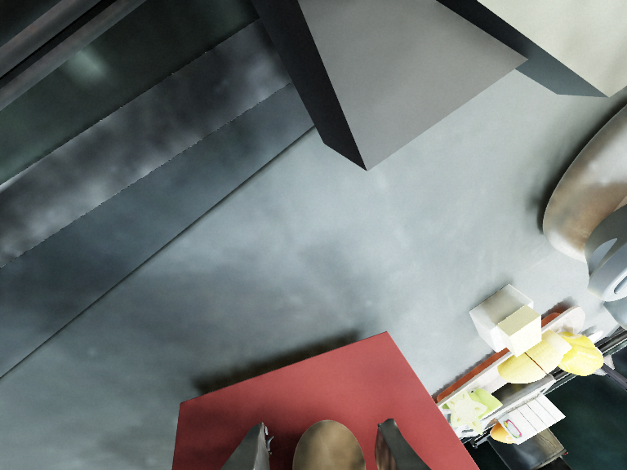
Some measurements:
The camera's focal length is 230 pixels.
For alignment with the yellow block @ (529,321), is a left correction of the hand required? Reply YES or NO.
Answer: NO
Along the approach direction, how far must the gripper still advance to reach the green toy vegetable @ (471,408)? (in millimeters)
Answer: 174 millimeters from the fingertips.
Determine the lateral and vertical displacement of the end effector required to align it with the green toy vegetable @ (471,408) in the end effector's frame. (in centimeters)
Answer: The gripper should go 20.0 centimeters right and 18.8 centimeters down.
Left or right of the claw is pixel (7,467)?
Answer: Left for pixel (7,467).
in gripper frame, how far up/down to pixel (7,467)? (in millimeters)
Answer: The up/down offset of pixel (7,467) from the tool axis, in the tool frame, is 39 millimeters down.
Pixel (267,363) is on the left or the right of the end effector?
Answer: I'd say left.
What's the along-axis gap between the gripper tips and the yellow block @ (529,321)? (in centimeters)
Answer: It's 7.0 centimeters.
